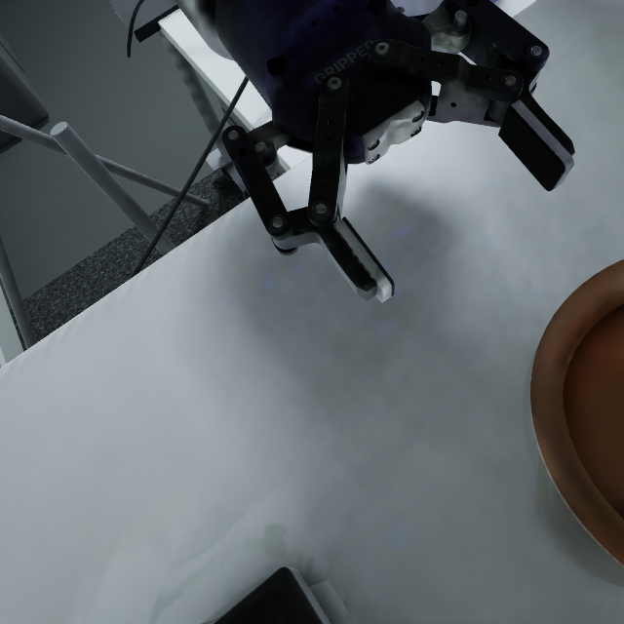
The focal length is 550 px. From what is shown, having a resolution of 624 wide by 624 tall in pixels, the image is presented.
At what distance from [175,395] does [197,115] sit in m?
1.730

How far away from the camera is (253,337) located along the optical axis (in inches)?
13.44

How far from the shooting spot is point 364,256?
0.744 feet

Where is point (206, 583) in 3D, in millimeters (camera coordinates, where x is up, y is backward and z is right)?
(-139, -280, -54)

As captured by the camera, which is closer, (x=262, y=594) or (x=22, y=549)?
(x=262, y=594)

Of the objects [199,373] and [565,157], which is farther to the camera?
[199,373]

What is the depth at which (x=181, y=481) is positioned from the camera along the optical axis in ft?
1.015

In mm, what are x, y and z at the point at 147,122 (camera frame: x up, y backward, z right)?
(669, -1928, -580)

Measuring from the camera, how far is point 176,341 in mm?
355

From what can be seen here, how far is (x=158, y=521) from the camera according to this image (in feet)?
0.991

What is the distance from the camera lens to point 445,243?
0.338 m

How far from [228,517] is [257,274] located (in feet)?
0.501

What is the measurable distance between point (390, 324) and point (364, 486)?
94mm

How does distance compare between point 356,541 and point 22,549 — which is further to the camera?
point 22,549

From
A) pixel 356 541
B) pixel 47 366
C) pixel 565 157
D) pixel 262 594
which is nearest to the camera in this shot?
pixel 565 157

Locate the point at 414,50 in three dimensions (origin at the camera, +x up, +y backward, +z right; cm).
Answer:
(11.5, -24.0, 4.5)

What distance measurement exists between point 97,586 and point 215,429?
102mm

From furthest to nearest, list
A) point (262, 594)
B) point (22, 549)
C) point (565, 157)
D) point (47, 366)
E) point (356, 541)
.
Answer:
point (47, 366) → point (22, 549) → point (356, 541) → point (262, 594) → point (565, 157)

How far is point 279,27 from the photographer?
23.6 centimetres

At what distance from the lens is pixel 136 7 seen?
0.798 meters

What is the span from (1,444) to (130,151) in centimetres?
170.6

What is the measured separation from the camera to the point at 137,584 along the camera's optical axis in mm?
289

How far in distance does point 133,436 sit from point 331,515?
132 mm
